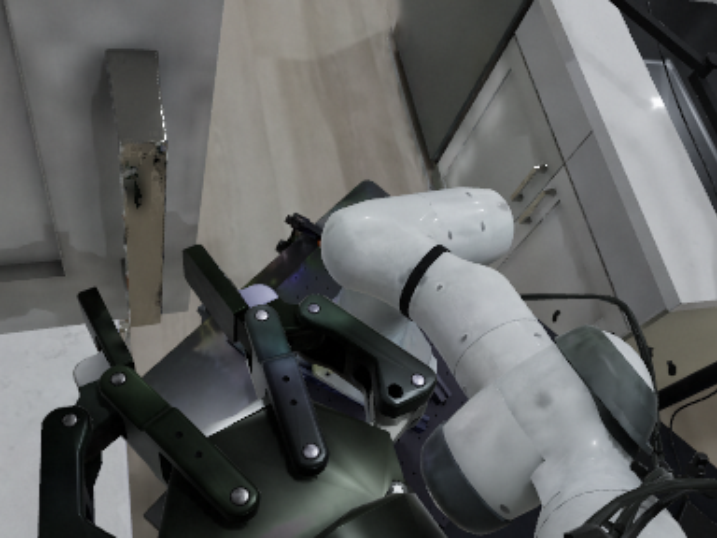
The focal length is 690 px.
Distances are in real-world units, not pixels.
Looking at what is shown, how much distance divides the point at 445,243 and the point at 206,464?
628mm

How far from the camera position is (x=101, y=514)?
82.0 cm

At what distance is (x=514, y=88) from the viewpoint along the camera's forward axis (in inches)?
71.38

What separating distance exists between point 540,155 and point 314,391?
3.063 feet

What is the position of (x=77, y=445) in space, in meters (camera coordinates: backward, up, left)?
(-0.217, -0.054, 0.085)

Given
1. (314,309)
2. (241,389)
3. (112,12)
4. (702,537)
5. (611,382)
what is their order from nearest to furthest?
(112,12), (314,309), (611,382), (241,389), (702,537)

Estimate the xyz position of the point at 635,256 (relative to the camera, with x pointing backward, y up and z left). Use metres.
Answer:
(-1.397, 0.025, -0.572)

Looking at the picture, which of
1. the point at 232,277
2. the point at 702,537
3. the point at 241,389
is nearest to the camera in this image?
the point at 241,389

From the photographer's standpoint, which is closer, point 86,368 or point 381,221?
point 86,368

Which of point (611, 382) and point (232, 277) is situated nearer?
point (611, 382)

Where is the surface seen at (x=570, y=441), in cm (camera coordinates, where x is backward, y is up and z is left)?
(-54.1, -13.7, -16.8)

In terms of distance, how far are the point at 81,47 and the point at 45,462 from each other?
0.123 metres

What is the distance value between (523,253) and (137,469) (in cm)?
112.2

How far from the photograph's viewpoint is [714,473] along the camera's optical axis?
125.9 centimetres

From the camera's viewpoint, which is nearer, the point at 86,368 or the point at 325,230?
the point at 86,368

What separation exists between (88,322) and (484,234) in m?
0.639

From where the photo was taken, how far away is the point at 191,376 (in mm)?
1085

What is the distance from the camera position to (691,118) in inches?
71.94

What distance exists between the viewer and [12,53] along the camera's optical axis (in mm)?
218

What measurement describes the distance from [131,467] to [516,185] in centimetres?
121.4

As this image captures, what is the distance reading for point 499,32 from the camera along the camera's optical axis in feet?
5.935

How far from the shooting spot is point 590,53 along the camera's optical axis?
4.773 ft

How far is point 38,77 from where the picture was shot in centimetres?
21.7
